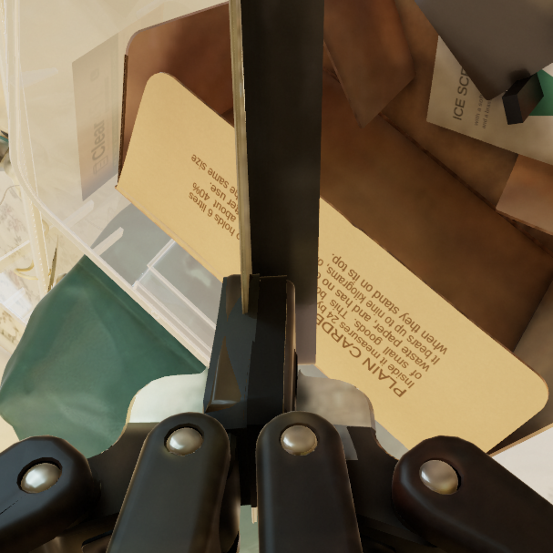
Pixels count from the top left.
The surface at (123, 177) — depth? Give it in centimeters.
40.4cm
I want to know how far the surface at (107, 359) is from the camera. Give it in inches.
19.3in
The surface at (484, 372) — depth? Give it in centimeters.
32.2cm
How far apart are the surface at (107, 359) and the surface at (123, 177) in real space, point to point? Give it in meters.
0.157m
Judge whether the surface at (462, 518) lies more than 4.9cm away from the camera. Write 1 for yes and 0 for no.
1
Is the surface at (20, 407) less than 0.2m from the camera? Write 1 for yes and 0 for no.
0
